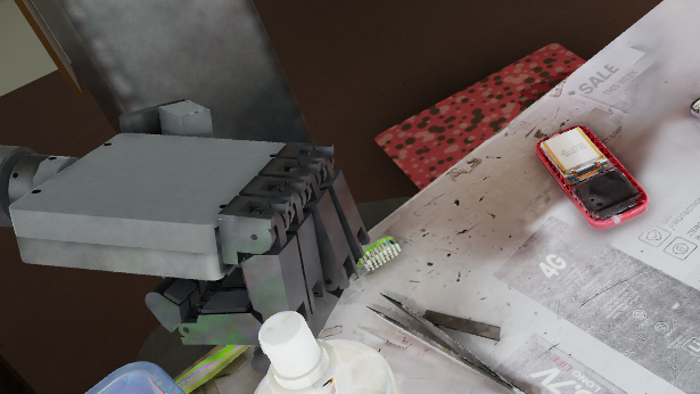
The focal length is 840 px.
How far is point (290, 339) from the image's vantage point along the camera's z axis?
337 mm

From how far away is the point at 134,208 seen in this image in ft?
1.53

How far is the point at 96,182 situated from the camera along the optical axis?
19.80 inches

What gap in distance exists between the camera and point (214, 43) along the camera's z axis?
734 millimetres

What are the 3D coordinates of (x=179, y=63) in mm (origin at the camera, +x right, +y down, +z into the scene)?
(-140, -110, 723)

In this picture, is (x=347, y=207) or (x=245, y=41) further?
(x=245, y=41)

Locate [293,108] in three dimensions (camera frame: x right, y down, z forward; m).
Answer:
(-0.052, -0.082, 0.805)

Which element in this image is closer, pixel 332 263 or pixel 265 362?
pixel 332 263

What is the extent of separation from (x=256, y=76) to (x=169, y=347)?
22.01 inches

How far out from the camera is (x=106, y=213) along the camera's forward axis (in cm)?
46.3

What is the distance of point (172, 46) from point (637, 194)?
391mm

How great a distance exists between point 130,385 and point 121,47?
287 millimetres

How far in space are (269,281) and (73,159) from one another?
161 millimetres

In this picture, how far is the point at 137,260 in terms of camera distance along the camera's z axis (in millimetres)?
465

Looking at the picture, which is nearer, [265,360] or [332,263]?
[332,263]

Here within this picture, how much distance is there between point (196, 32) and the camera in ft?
2.37

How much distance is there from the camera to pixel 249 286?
1.512ft
